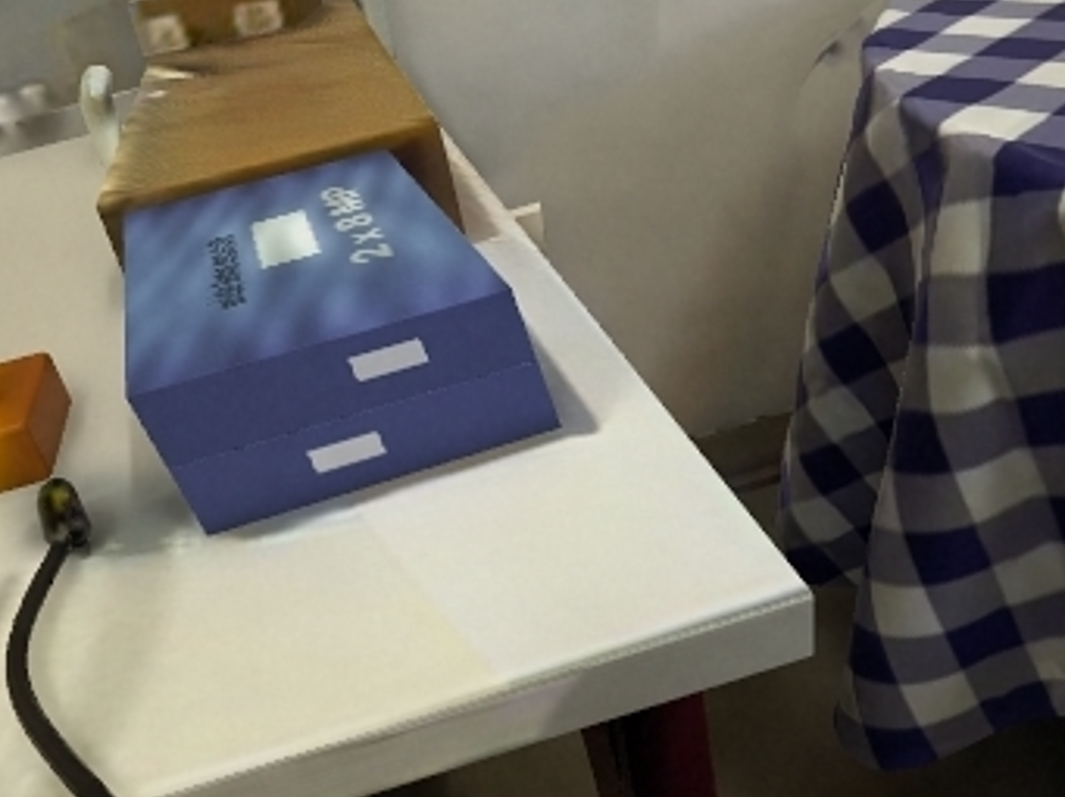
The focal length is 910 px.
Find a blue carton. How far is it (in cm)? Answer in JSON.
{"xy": [338, 317], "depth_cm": 35.3}
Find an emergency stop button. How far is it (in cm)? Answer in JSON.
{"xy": [17, 442], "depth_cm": 40.0}
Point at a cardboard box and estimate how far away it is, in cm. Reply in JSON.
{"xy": [245, 114], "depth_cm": 59.6}
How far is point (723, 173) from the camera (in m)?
1.115
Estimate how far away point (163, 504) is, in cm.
38.0
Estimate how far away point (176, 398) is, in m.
0.337
